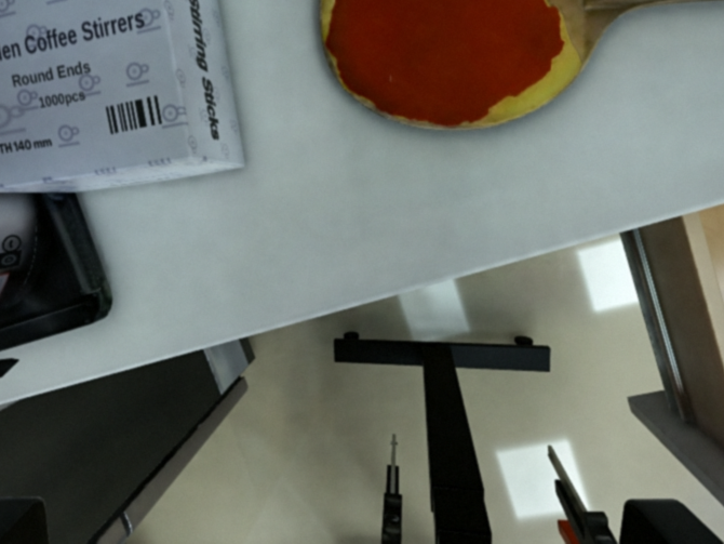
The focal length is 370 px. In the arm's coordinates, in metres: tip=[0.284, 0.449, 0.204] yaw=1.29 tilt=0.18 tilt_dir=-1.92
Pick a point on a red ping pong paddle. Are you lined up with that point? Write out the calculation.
Red ping pong paddle: pixel (459, 9)
Spot straight below the gripper: (392, 266)
Error right in the image: about 0.037 m
Error up in the image: about 0.160 m
Image right, in the arm's axes = (cos(yaw), sin(yaw)) = (cos(1.29), sin(1.29)) = (0.277, 0.961)
Image up, in the arm's axes = (-sin(yaw), cos(yaw)) = (-0.961, 0.277)
Move = error right * image right + error up * image up = 0.037 * (0.277, 0.961) + 0.160 * (-0.961, 0.277) = (-0.144, 0.080) m
New position = tip + move = (0.284, 0.449) + (-0.144, 0.080) = (0.140, 0.529) m
Distance to move = sqrt((-0.144)^2 + 0.080^2) = 0.165 m
Lined up (within 0.02 m)? 0.165 >= 0.02, so no
